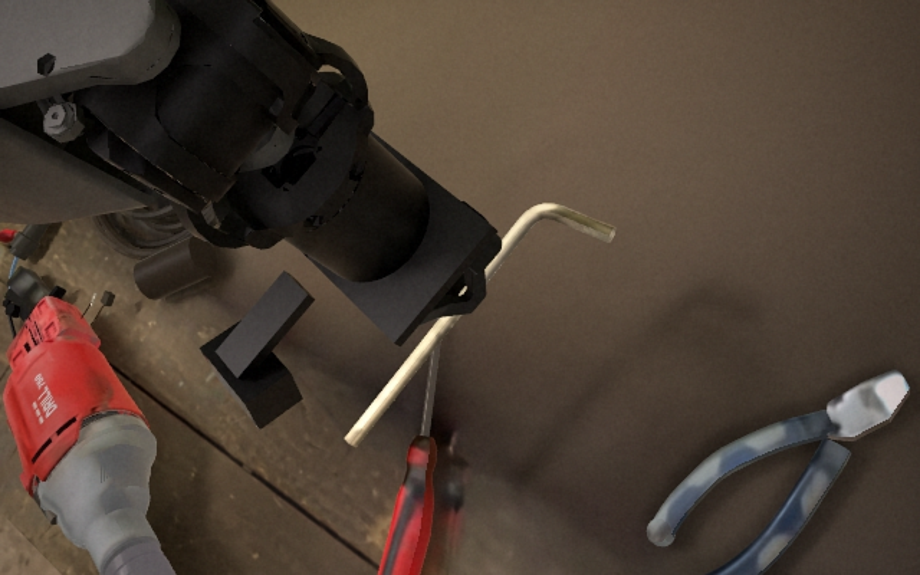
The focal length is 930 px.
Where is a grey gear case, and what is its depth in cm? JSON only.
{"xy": [95, 488], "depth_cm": 61.7}
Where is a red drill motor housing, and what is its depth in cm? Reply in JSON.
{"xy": [56, 329], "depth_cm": 69.9}
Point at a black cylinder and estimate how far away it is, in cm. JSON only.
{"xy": [167, 275], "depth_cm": 70.1}
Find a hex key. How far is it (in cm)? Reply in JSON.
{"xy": [378, 411], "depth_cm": 50.4}
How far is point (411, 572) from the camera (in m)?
0.540
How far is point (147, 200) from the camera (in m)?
0.366
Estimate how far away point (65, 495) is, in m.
0.623
